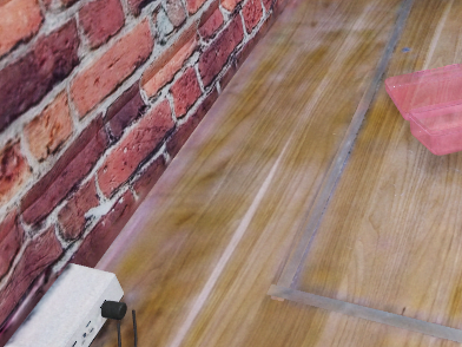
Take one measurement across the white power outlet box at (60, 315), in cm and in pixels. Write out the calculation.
Actual span ≈ 8.3 cm
Edges: (39, 301), (94, 339)
Span in pixels = sqrt((94 - 39)^2 + (339 - 301)^2) = 67 px
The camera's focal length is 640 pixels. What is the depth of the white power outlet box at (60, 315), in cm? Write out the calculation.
Distance = focal length * actual span / span in pixels = 640 * 8.3 / 67 = 79.3 cm
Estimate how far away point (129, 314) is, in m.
0.843
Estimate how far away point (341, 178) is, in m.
1.000
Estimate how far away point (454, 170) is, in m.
0.999
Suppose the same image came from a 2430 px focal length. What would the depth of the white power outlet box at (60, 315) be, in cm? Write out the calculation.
Distance = focal length * actual span / span in pixels = 2430 * 8.3 / 67 = 301.0 cm
